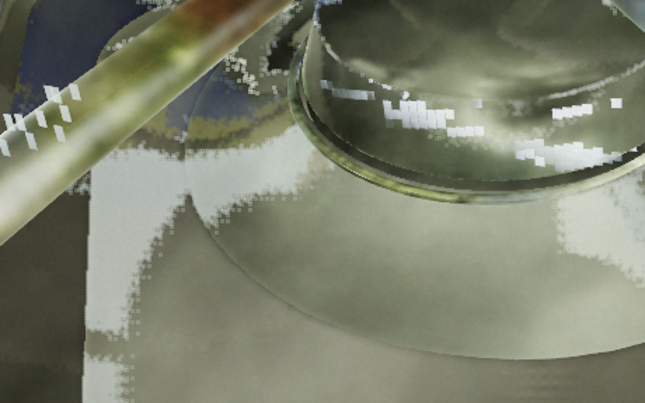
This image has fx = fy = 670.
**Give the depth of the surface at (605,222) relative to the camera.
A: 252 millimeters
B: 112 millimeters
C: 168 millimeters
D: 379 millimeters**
B

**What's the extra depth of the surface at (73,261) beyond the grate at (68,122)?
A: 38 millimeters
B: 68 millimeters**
B

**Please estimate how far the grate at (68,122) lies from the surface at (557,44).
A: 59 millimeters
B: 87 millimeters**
B

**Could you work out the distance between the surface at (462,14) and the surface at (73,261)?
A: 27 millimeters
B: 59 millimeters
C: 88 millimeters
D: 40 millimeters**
C

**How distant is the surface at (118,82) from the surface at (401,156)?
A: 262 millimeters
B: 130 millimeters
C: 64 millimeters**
C

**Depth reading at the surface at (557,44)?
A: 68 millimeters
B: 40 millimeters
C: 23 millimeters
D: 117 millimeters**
D

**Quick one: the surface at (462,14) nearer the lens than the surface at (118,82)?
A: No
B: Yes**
A

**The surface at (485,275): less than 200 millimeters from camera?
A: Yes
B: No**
A

